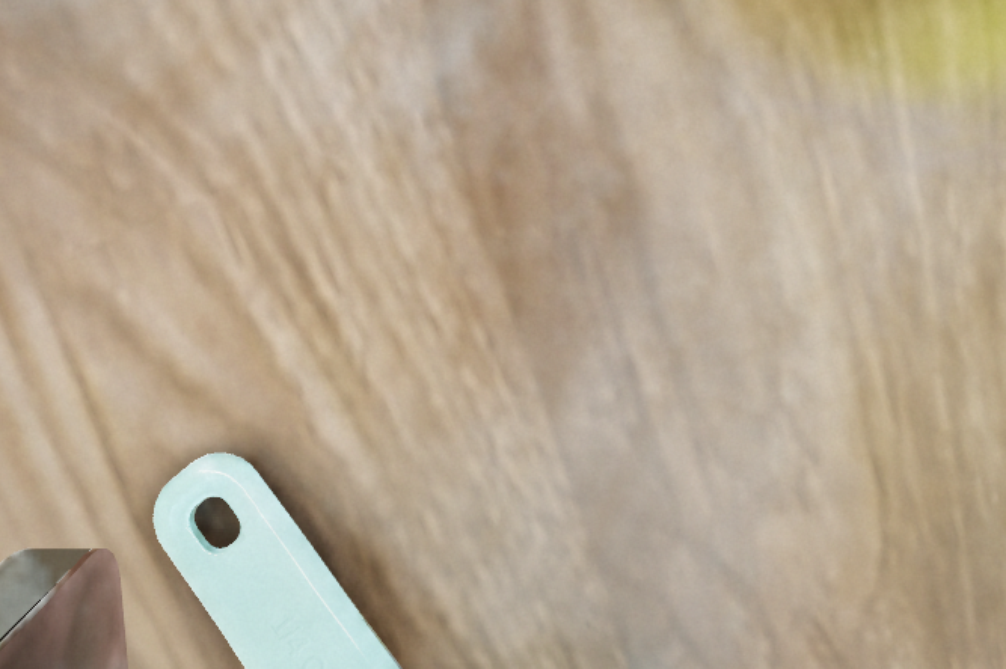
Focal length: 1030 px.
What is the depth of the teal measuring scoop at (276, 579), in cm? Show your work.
Physical span: about 2.2 cm
Opposite edges: (217, 623), (316, 551)
Span in pixels = sqrt((316 - 217)^2 + (623 - 551)^2) = 122 px
Depth = focal length * physical span / span in pixels = 1030 * 2.2 / 122 = 18.6 cm
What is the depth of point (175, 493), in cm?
18.5
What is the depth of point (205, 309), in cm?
18.4
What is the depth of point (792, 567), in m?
0.20
